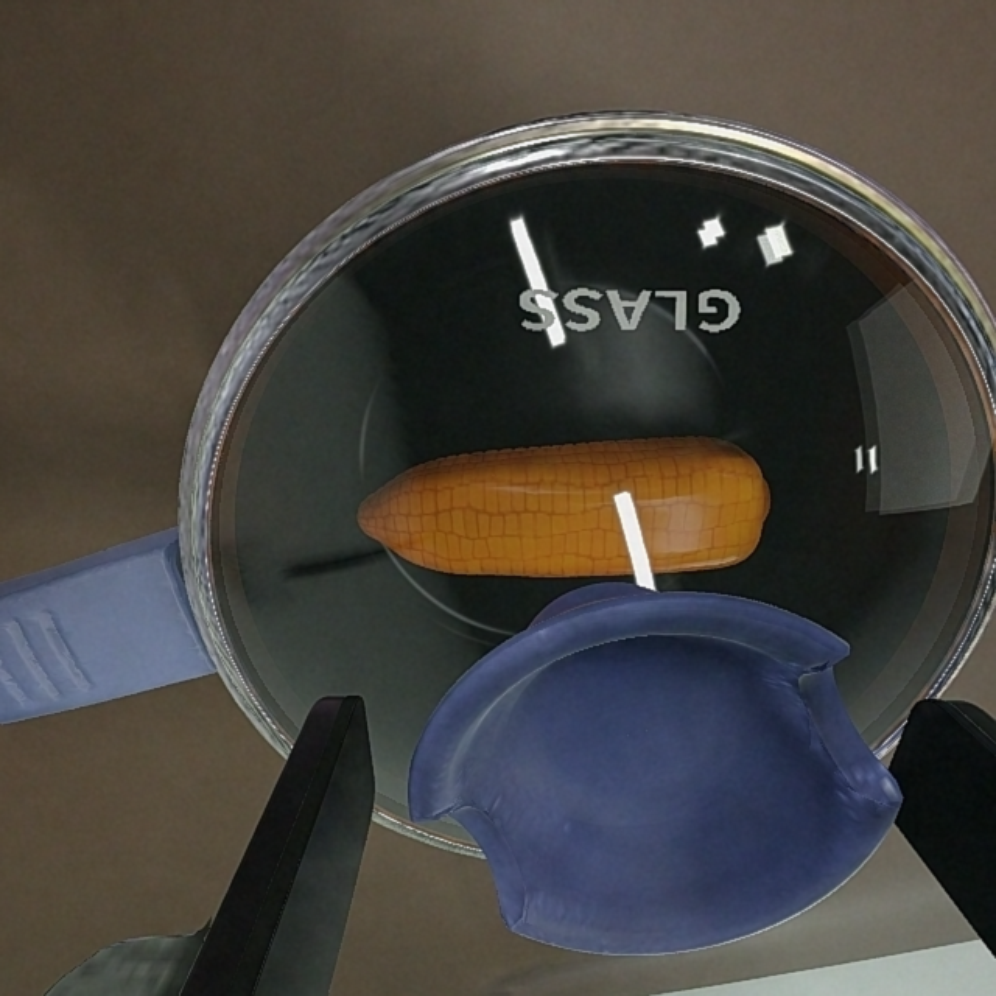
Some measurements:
Measured at the fingertips, my distance to the clear glass lid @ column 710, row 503 is 36 millimeters.
To land the fingertips on pixel column 922, row 204, translate the gripper 112 millimeters right, 90 millimeters up and 111 millimeters forward.
The forward distance from the fingertips along the gripper's pointing direction to pixel column 512, row 122 is 114 millimeters.
Relative to the gripper, pixel column 125, row 360 is on the left.
In the tool frame, the up-or-down offset from the tool line to pixel column 125, row 360 is 43 millimeters up.
The sideways and vertical offset from the gripper's axis to pixel column 512, row 122 is 16 millimeters left and 112 millimeters up.
